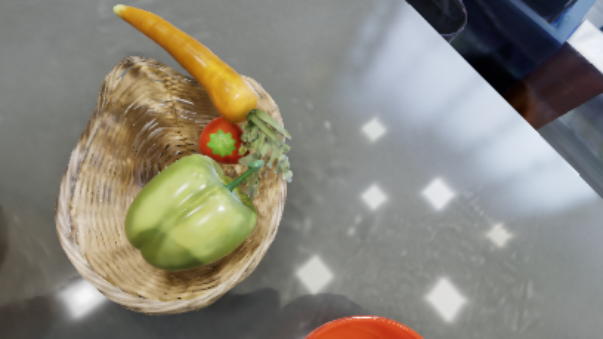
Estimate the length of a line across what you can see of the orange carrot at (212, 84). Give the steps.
Real span ≈ 18.5 cm
Endpoints: (153, 13), (291, 179)
Span in the image = √((291 - 153)² + (179 - 13)²) = 216 px
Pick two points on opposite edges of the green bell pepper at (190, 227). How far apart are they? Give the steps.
Real span ≈ 8.3 cm
Endpoints: (186, 270), (197, 154)
Span in the image = √((197 - 186)² + (270 - 154)²) = 117 px
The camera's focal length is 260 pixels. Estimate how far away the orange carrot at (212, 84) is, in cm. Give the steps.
Depth = focal length × real span / span in the image = 260 × 18.5 / 216 = 22.3 cm
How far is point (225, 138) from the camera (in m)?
0.232
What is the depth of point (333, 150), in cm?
31.3
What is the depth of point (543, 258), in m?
0.331
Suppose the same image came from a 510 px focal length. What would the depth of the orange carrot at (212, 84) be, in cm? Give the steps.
Depth = focal length × real span / span in the image = 510 × 18.5 / 216 = 43.7 cm
